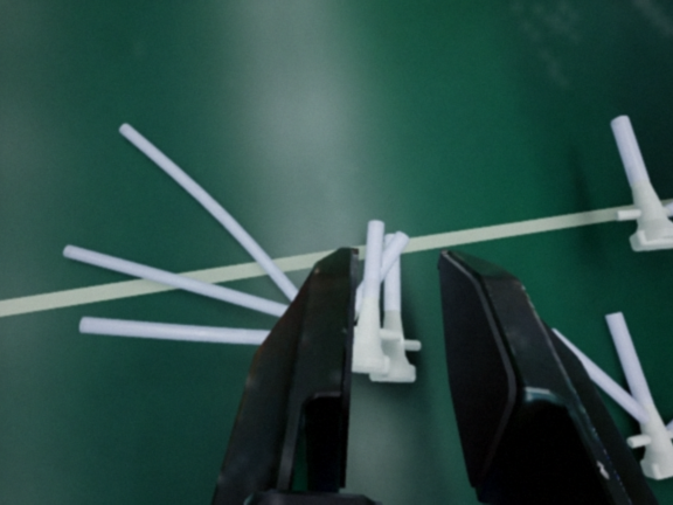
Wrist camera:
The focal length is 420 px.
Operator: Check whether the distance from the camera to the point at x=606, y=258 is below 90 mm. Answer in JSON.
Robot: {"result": false}
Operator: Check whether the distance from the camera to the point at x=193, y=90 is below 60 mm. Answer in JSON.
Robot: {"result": false}
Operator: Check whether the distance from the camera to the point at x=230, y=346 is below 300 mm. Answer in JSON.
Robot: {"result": true}
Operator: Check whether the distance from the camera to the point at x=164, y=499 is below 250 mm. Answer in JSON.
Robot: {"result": true}
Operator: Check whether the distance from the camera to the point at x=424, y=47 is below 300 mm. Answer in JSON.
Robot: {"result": true}
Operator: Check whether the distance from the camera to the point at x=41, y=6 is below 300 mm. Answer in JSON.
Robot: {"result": true}
